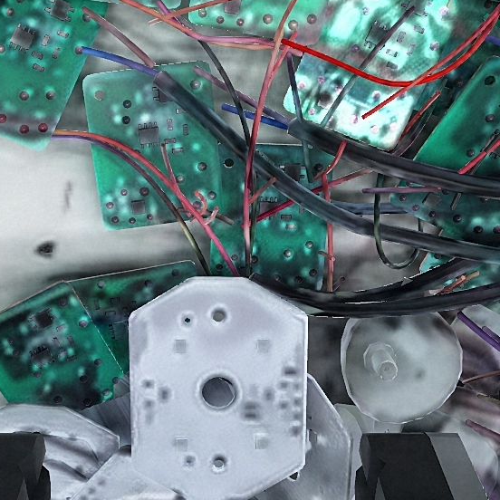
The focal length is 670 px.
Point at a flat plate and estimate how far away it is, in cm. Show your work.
Pixel: (265, 349)
Edge pixels: (130, 388), (307, 388)
Size in the image = 307 - 130 = 177 px
Actual size ≈ 4.5 cm
Depth = focal length · actual size / size in the image = 670 · 4.5 / 177 = 17.0 cm
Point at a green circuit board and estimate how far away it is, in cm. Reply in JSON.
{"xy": [494, 143], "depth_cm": 15.1}
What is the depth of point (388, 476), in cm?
9.6
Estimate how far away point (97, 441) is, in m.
0.185
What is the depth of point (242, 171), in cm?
17.4
